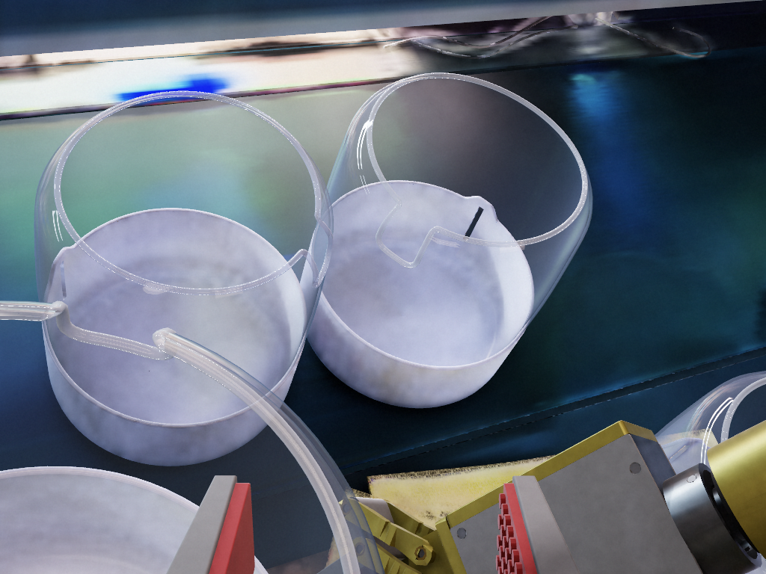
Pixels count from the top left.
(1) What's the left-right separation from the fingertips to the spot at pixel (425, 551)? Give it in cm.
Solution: 2.0 centimetres to the right, approximately.
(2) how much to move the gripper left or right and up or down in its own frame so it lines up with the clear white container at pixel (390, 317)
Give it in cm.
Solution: Go 0.7 centimetres to the right and 9.8 centimetres down.
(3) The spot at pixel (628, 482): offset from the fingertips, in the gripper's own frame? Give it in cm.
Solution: Using the gripper's own axes, the move from the fingertips to the spot at pixel (628, 482) is 9.5 centimetres to the right, 7.0 centimetres down and 13.1 centimetres forward.
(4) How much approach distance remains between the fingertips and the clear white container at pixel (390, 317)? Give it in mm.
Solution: About 380 millimetres, forward only.
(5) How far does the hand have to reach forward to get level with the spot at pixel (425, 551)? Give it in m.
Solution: Around 0.160 metres to go.
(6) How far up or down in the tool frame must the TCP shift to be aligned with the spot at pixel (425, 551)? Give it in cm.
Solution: For the arm to point straight at the spot at pixel (425, 551), its up/down shift in the gripper's frame is 12.2 centimetres down.
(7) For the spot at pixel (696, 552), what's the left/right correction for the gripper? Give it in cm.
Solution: Something like 11.5 centimetres to the right.
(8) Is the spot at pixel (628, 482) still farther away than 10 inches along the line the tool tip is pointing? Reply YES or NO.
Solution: NO
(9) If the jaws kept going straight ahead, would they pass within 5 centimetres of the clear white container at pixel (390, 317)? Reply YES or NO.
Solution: NO
